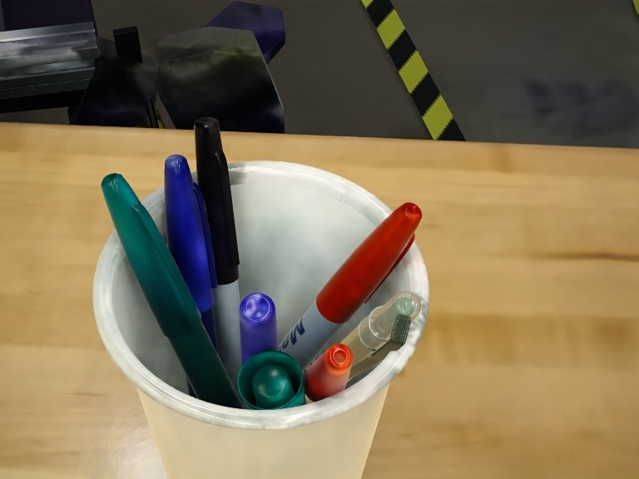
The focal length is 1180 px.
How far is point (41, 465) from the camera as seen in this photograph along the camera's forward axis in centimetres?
43.2

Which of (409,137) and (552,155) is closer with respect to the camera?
(552,155)

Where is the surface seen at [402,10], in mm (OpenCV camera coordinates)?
(145, -401, 2059)

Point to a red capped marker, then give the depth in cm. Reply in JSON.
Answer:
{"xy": [301, 343], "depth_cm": 36.0}

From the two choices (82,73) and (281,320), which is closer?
(281,320)

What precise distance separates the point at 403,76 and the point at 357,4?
0.207 meters

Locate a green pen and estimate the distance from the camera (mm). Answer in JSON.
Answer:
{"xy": [198, 367], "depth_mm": 346}

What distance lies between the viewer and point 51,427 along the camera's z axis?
442mm

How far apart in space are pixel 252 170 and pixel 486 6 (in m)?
1.796

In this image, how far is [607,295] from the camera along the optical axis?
49.0 centimetres

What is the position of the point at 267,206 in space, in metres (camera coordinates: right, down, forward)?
(-0.016, -0.010, 0.358)

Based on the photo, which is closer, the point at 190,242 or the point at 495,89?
the point at 190,242

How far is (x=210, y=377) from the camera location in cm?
35.0

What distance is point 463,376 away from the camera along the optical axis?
462 mm

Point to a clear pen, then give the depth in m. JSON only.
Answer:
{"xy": [368, 341], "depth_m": 0.322}

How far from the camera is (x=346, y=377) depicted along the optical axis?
28.7 centimetres

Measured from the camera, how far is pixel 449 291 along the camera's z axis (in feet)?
1.604

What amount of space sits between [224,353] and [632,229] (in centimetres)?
22.6

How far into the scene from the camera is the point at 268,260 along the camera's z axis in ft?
1.231

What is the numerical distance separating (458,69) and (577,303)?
1516mm
